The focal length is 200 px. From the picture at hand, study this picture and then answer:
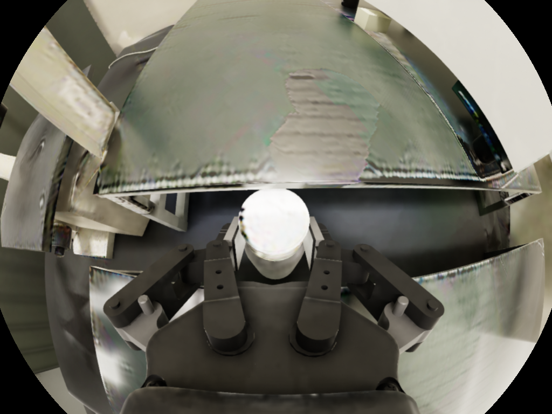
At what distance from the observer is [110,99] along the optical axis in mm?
373

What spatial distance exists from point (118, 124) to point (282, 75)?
5.94 inches

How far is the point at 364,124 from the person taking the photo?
0.129 meters

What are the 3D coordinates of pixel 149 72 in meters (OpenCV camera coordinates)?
(-0.137, -0.145, 0.154)

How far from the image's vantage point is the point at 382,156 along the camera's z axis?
0.398 feet

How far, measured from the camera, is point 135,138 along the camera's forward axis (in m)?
0.127

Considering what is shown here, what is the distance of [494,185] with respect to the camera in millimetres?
118

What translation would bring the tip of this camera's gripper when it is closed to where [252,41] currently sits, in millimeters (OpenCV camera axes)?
(-24, -191, 18)

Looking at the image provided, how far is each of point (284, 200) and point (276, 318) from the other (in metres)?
0.078

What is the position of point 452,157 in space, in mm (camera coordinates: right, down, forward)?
(152, -43, 124)

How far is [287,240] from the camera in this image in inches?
4.58

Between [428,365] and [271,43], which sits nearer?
[428,365]

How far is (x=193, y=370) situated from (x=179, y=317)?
0.023 meters

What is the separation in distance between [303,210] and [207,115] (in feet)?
0.314

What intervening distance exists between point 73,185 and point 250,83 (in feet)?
0.683

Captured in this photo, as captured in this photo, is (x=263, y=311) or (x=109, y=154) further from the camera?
(x=109, y=154)

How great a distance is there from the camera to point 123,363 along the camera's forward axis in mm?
92

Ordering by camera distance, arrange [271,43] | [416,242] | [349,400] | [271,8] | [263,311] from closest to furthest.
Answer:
[349,400] < [263,311] < [271,43] < [271,8] < [416,242]

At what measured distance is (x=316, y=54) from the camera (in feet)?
0.509

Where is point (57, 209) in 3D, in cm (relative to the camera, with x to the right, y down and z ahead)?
(-24.6, 0.3, 13.2)

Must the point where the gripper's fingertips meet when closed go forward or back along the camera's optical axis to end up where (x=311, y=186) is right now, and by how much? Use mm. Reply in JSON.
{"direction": "back", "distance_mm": 22}

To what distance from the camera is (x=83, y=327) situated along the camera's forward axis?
21.5cm

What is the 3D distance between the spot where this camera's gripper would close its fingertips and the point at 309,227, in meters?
0.029

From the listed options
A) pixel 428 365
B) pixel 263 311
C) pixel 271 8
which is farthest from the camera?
pixel 271 8

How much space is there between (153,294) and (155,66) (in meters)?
0.224

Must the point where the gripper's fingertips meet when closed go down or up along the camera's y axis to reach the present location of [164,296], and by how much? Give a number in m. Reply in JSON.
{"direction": "down", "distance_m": 0.023}

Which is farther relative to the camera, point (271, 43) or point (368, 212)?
point (368, 212)
